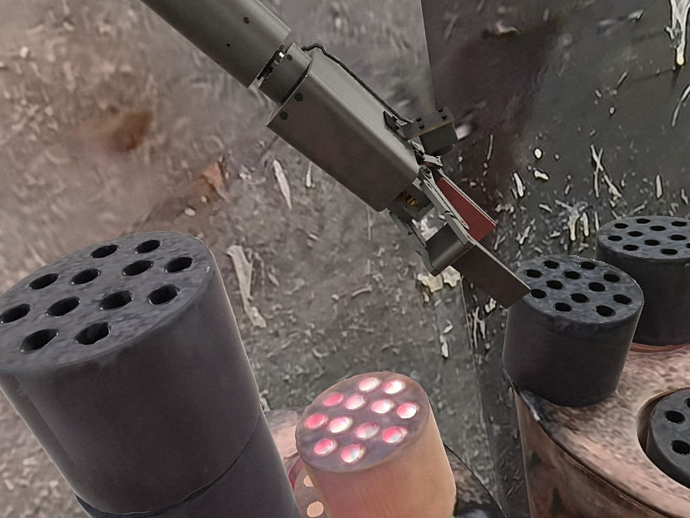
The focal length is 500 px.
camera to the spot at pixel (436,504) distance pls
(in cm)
34.1 cm.
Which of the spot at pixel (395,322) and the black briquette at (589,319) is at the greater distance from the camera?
The spot at pixel (395,322).
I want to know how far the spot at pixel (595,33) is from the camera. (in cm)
58.5 cm.
